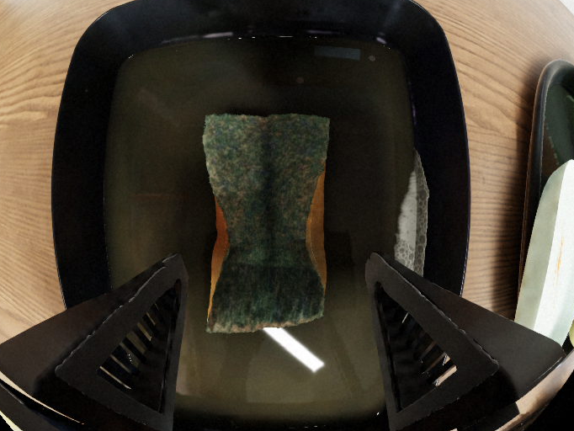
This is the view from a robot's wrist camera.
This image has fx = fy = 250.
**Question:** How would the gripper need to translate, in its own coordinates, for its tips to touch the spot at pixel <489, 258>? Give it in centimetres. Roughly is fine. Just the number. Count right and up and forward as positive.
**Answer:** (15, -3, 2)

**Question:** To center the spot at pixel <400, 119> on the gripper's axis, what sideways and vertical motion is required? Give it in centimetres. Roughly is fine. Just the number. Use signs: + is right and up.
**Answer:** (7, 5)

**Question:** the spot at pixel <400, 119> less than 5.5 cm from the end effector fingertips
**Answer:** no

